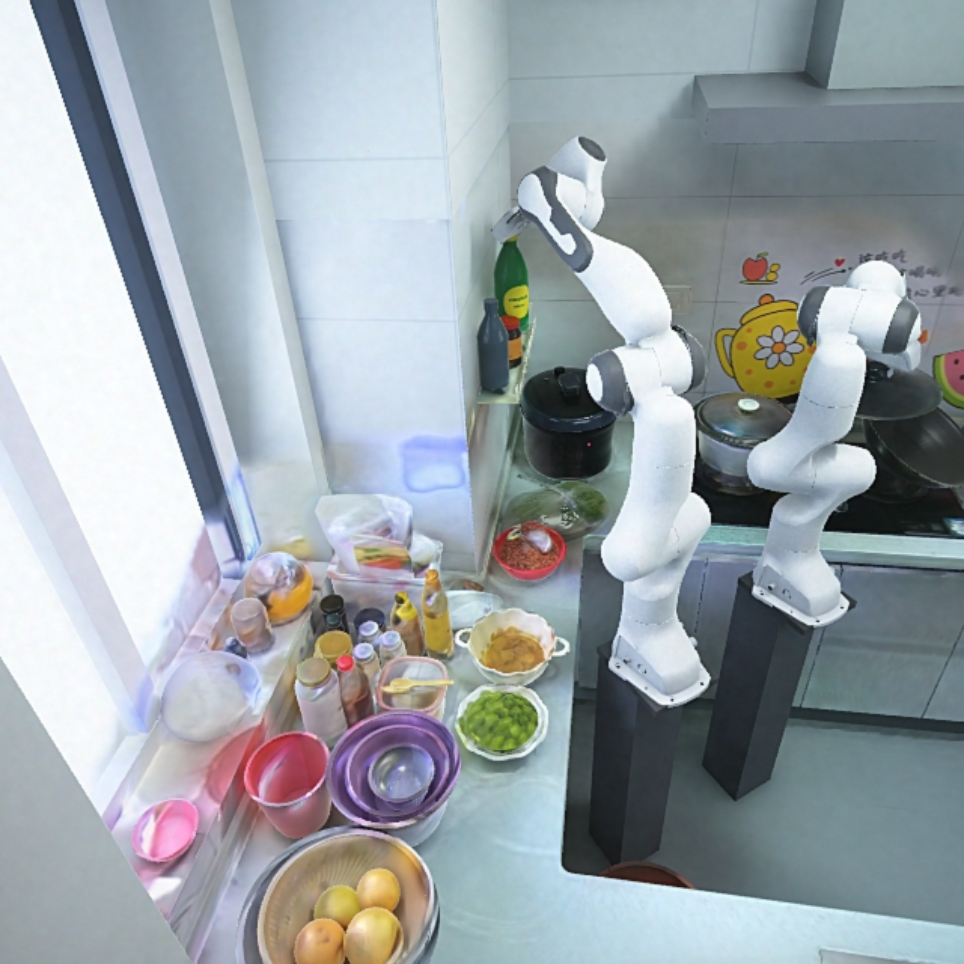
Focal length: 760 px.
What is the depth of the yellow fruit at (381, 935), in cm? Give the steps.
Real span: about 8.4 cm
Edges: (345, 935), (403, 935)
Span in the image = 403 - 345 = 58 px
Depth = focal length * real span / span in the image = 760 * 8.4 / 58 = 110.1 cm
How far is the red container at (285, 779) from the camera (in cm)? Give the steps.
Real span: about 18.1 cm
Edges: (285, 732), (289, 837)
Span in the image = sqrt((289 - 285)^2 + (837 - 732)^2) = 105 px
Depth = focal length * real span / span in the image = 760 * 18.1 / 105 = 131.0 cm
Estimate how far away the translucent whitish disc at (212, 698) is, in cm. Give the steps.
Real span: about 16.7 cm
Edges: (179, 665), (239, 725)
Span in the image = sqrt((239 - 179)^2 + (725 - 665)^2) = 85 px
Depth = focal length * real span / span in the image = 760 * 16.7 / 85 = 149.3 cm
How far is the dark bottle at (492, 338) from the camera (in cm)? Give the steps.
Real span: about 20.4 cm
Edges: (492, 298), (492, 390)
Span in the image = 390 - 298 = 92 px
Depth = focal length * real span / span in the image = 760 * 20.4 / 92 = 168.5 cm
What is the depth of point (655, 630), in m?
1.559
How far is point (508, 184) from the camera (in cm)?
206.5
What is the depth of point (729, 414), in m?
2.086
